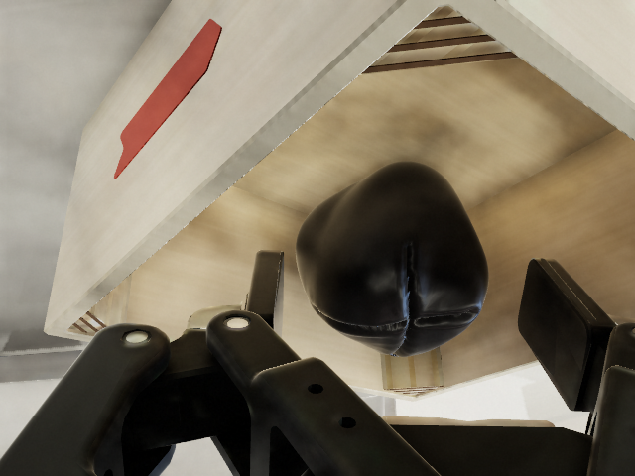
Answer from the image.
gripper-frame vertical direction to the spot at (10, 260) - Down
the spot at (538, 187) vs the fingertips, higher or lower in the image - Higher
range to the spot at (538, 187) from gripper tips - 2.5 inches
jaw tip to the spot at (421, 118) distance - 1.8 inches
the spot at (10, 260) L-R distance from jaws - Left by 5.8 inches
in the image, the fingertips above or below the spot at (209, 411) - Above
